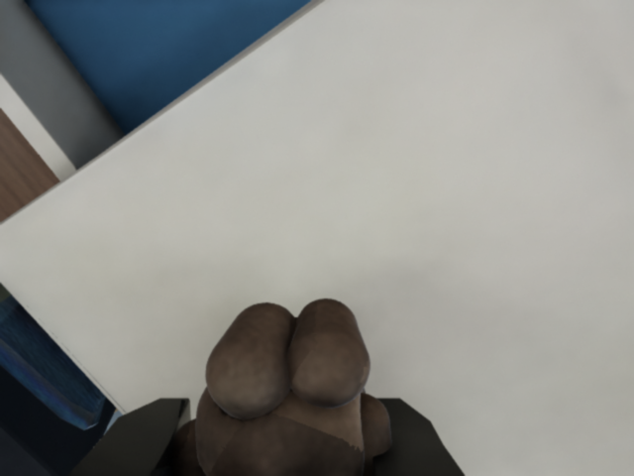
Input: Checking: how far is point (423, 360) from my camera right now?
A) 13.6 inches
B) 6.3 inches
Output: B)
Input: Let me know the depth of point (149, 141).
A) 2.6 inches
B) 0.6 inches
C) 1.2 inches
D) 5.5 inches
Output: D)
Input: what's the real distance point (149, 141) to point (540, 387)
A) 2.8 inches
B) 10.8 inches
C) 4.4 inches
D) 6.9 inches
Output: C)
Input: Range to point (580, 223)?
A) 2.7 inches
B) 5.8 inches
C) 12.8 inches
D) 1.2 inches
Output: B)
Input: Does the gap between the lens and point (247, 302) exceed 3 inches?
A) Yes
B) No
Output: A)
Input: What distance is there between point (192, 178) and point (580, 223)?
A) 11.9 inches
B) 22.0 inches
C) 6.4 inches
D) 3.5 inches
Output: D)
